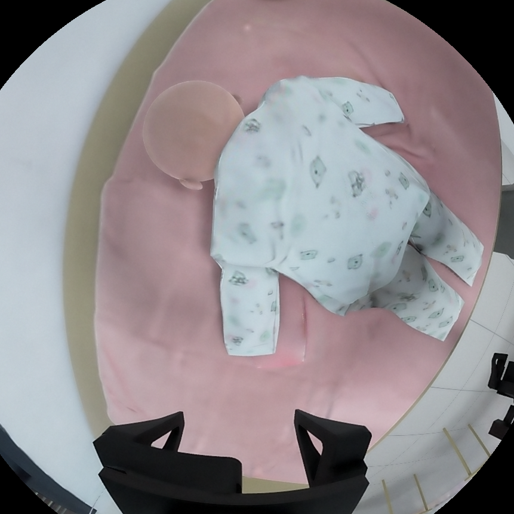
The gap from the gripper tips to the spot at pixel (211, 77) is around 41.3 centimeters.
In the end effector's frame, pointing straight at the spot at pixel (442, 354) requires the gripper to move down.
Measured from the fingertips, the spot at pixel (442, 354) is 38.3 centimeters away.
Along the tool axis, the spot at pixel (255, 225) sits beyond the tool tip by 3.2 centimeters.
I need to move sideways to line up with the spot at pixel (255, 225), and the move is 1.4 centimeters to the right.
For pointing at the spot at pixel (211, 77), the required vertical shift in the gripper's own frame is up.
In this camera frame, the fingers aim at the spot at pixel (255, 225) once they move up.
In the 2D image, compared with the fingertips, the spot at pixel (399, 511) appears lower.
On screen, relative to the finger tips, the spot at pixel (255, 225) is higher.
